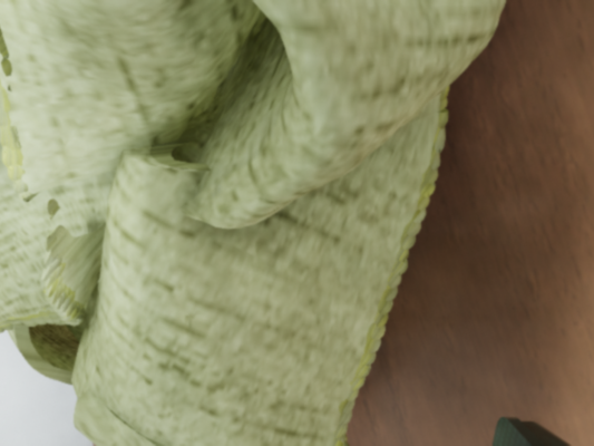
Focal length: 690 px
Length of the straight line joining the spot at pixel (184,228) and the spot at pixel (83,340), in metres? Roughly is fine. roughly 0.05 metres
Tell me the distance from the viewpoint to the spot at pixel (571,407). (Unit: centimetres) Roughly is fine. roughly 15 centimetres
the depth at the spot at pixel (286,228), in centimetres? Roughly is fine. roughly 12 centimetres
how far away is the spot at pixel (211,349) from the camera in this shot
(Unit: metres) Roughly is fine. roughly 0.12 metres
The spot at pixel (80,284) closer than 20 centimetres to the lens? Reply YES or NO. YES
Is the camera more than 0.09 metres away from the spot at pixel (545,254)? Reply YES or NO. YES
